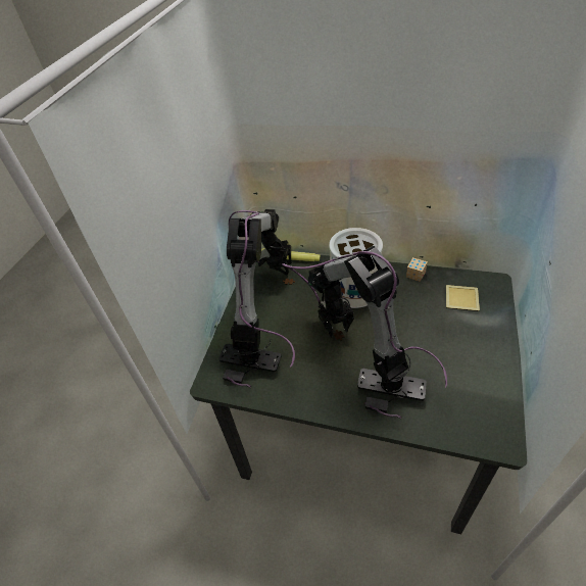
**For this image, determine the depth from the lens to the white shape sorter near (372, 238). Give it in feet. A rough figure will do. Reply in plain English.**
About 5 ft.

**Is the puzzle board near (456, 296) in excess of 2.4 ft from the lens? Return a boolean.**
true

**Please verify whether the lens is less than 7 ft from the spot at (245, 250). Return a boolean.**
true

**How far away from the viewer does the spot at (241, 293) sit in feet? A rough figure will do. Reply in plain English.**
Depth: 5 ft.

